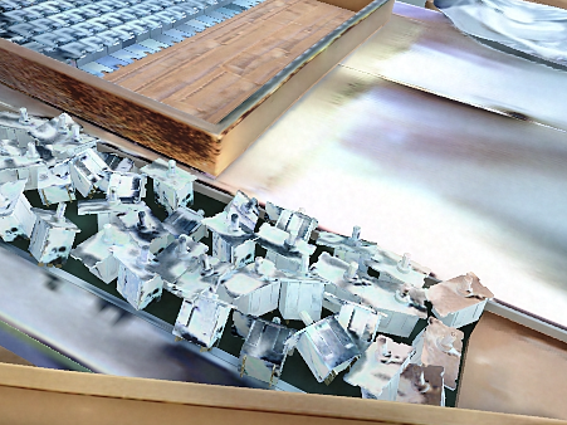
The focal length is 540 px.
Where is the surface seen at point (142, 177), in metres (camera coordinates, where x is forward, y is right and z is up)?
(0.428, -0.114, 0.028)

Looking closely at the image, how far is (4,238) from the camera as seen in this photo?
38.1 centimetres

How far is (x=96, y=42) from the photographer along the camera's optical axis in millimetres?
528

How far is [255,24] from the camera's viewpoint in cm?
71.1

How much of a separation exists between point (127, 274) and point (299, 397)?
0.14 meters

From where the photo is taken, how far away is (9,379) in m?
0.25

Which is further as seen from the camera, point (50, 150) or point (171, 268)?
point (50, 150)

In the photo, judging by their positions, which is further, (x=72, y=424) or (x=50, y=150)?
(x=50, y=150)

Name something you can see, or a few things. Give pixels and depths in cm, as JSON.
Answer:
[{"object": "boxy mechanism", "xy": [269, 352], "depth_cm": 32.0}]

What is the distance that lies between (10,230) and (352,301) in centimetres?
24.7

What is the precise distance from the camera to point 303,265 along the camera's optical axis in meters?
0.36

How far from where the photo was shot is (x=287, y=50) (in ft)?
2.16

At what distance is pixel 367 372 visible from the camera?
31.4cm

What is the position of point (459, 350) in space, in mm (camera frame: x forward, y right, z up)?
(344, 108, -84)

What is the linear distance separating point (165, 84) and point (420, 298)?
13.27 inches

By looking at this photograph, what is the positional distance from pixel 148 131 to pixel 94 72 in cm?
14.8

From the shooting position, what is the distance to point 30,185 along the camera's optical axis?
0.42m

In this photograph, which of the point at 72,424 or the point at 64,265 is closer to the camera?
the point at 72,424
